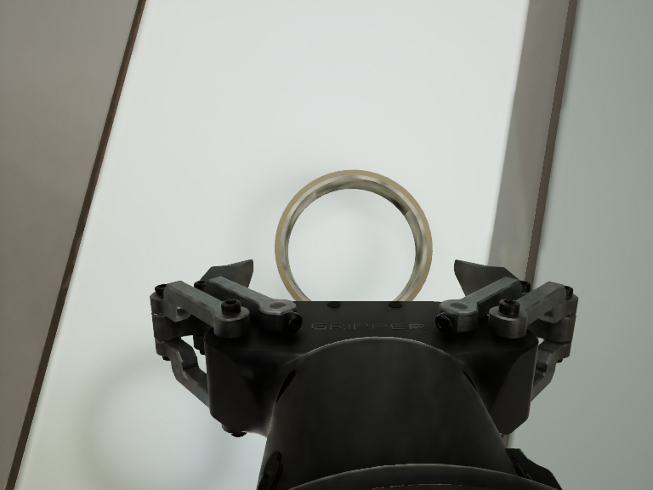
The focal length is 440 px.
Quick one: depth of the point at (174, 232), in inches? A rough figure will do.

10 in.

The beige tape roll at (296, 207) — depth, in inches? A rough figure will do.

9 in.

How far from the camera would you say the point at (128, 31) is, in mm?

277 mm.

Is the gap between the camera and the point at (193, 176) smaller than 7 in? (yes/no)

No.

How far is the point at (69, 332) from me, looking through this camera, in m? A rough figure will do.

0.25 m.

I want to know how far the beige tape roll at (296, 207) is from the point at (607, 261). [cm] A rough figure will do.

18 cm.

